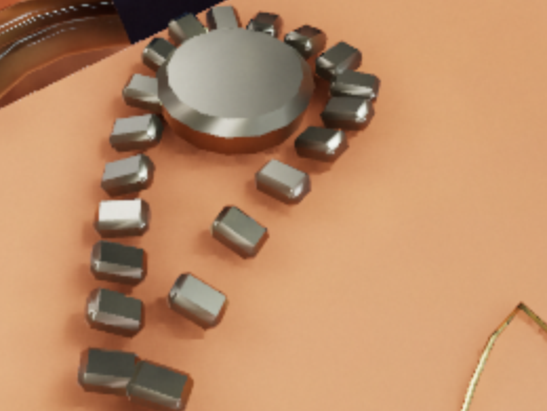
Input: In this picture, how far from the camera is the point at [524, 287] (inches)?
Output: That's 5.7 inches.
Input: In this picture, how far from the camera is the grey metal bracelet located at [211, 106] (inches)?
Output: That's 5.9 inches.
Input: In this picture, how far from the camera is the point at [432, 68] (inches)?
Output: That's 6.7 inches.
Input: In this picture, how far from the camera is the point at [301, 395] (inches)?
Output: That's 5.2 inches.
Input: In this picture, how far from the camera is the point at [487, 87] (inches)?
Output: That's 6.7 inches.
